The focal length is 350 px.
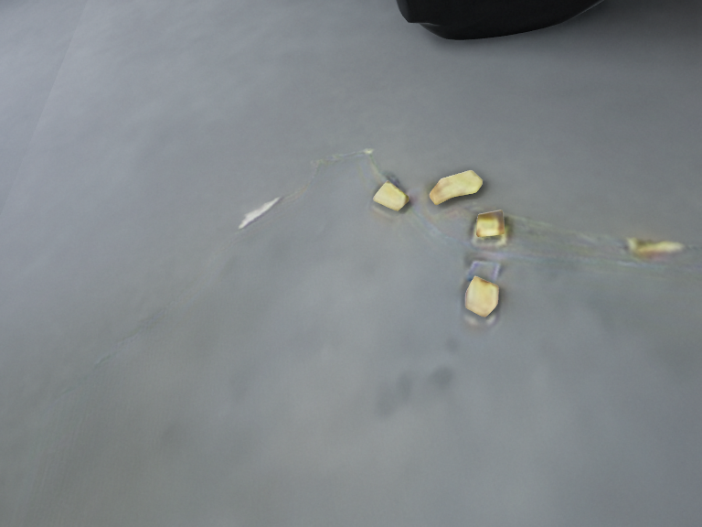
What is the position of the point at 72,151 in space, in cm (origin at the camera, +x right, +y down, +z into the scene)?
(-45.8, -18.4, 57.6)

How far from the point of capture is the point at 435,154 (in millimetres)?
387

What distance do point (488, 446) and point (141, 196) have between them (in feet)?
1.624

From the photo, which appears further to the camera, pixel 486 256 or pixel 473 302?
pixel 486 256

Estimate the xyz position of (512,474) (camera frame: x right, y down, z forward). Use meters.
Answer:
(0.107, 0.140, 0.233)

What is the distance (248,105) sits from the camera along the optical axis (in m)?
0.520

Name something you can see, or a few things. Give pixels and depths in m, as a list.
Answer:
- pale yellow scrap (394,202): 0.358 m

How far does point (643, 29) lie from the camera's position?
0.404 metres

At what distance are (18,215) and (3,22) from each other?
3.250ft

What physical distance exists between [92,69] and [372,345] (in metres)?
0.836

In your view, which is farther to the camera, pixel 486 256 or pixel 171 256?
pixel 171 256

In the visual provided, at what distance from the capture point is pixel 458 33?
46.5 centimetres

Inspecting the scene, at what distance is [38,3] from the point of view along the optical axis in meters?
1.054

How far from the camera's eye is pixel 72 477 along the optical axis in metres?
0.304

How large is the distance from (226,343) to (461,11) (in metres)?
0.467

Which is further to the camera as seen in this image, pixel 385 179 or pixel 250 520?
pixel 385 179

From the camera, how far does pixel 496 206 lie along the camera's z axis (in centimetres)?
33.6

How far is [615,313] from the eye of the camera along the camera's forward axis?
0.266m
